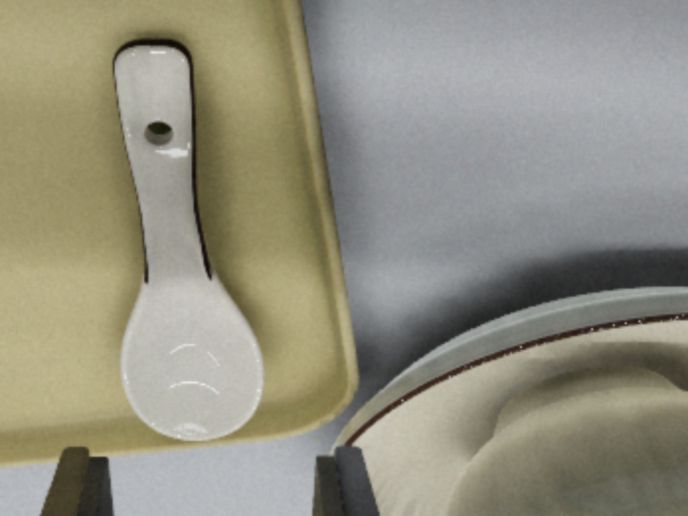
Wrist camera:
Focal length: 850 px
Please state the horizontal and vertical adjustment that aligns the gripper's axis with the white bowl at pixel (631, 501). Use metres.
0.103 m right and 0.052 m down to line up with the white bowl.
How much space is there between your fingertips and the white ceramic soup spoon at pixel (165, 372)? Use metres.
It measures 0.123 m.
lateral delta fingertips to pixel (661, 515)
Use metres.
0.108 m right, approximately.
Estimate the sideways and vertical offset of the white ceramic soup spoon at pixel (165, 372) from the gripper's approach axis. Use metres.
The sideways and vertical offset from the gripper's axis to the white ceramic soup spoon at pixel (165, 372) is 0.018 m left and 0.054 m down.
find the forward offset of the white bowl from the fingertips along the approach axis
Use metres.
The white bowl: 0.052 m.
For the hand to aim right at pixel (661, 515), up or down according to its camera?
Down.
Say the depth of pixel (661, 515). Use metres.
The camera is 0.209 m from pixel (661, 515).
